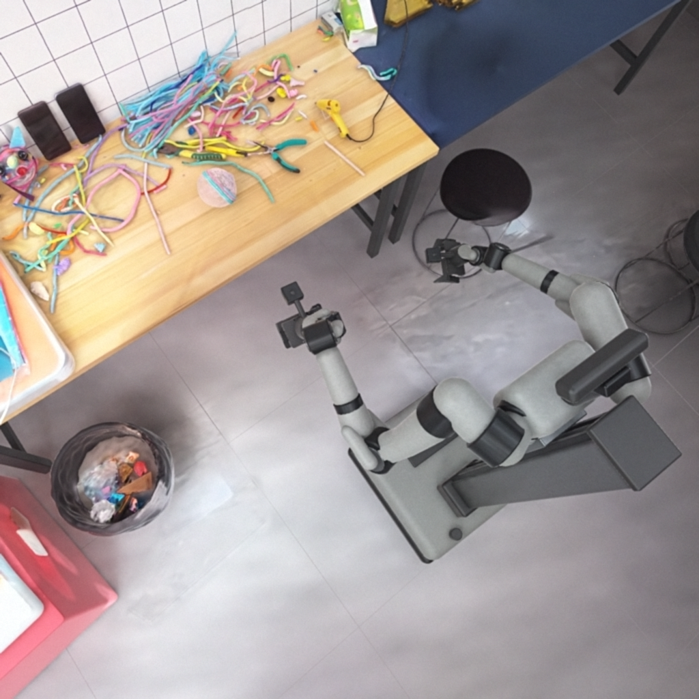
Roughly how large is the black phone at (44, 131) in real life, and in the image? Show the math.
True size ~ 15.8 cm
Edge pixels: (30, 105), (59, 156)
Size in the image = sqrt((59 - 30)**2 + (156 - 105)**2) = 59 px
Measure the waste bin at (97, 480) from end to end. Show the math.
True size ~ 34.8 cm
Edge pixels: (112, 421), (112, 535)
Size in the image = 535 - 421 = 114 px
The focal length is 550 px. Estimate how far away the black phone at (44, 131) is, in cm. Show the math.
Distance = focal length * true size / size in the image = 550 * 15.8 / 59 = 147.3 cm
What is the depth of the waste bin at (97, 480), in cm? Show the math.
Distance = focal length * true size / size in the image = 550 * 34.8 / 114 = 167.9 cm
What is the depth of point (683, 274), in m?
2.483
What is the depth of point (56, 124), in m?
1.475
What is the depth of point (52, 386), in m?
1.338
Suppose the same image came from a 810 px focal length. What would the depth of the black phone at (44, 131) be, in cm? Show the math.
Distance = focal length * true size / size in the image = 810 * 15.8 / 59 = 216.9 cm
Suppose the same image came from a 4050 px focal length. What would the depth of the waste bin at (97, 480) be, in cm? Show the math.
Distance = focal length * true size / size in the image = 4050 * 34.8 / 114 = 1236.3 cm
